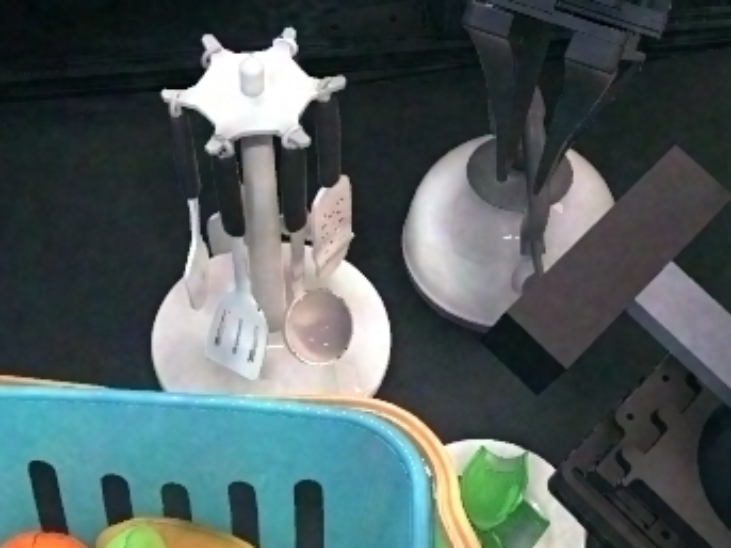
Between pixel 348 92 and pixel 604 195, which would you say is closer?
pixel 604 195

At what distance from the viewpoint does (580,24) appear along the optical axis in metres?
0.552

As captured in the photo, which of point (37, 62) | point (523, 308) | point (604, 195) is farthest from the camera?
point (37, 62)

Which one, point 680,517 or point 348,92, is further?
point 348,92

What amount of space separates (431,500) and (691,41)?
1.504 feet

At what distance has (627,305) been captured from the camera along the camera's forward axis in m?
0.430

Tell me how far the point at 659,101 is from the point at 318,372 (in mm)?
308

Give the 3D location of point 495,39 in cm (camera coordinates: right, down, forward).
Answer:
(5.4, -9.7, 57.3)

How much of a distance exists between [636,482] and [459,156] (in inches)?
14.23

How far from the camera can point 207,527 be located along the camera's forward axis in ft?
2.133

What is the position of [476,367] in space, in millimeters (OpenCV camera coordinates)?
(61, 52, 766)

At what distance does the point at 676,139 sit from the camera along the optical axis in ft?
2.866

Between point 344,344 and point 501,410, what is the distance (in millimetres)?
99

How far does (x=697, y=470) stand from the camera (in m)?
0.448

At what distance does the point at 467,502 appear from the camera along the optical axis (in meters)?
0.687

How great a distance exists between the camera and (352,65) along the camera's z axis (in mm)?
909

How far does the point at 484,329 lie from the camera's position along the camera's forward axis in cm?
77.4
